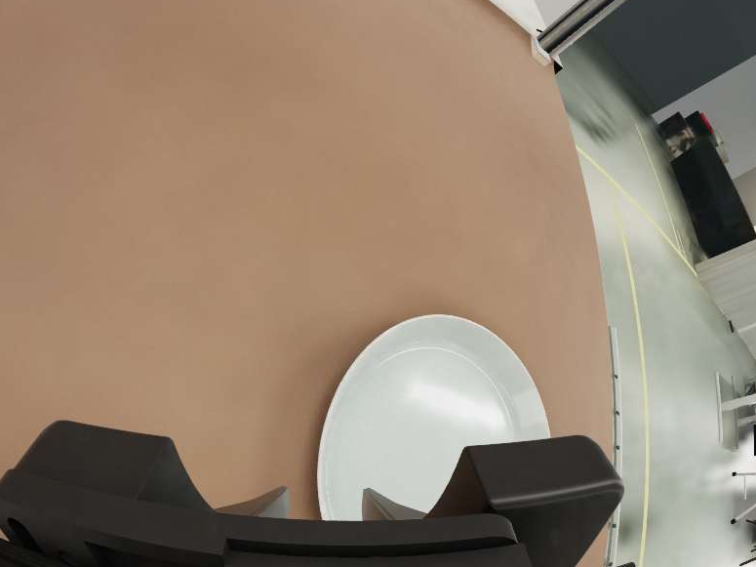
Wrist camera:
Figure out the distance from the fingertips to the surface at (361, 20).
0.422 m
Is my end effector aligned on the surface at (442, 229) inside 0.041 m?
no
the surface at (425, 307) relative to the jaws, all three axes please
right: 0.063 m; up: 0.009 m; forward: 0.147 m
